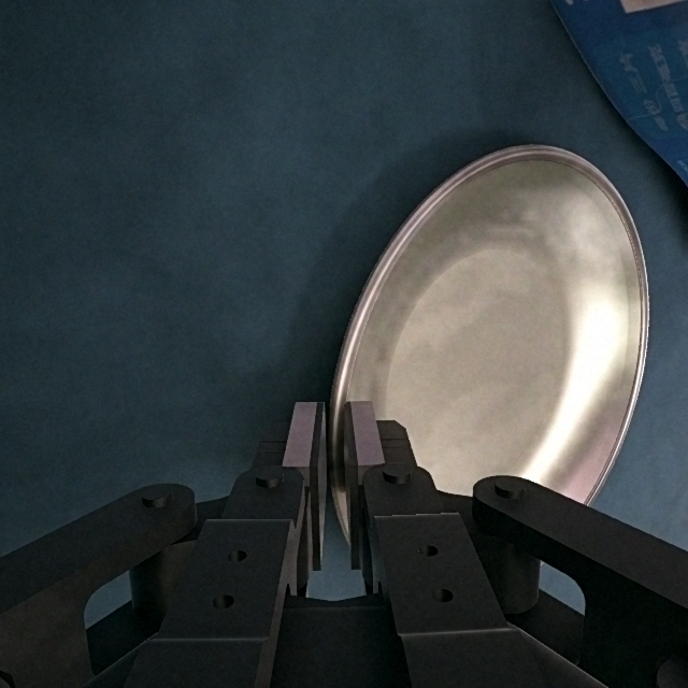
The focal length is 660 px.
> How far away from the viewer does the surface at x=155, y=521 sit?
10.2 cm
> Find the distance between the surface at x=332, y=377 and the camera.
17.2 cm
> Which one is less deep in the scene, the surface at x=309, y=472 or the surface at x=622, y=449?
the surface at x=309, y=472
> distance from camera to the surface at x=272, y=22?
14.2 cm
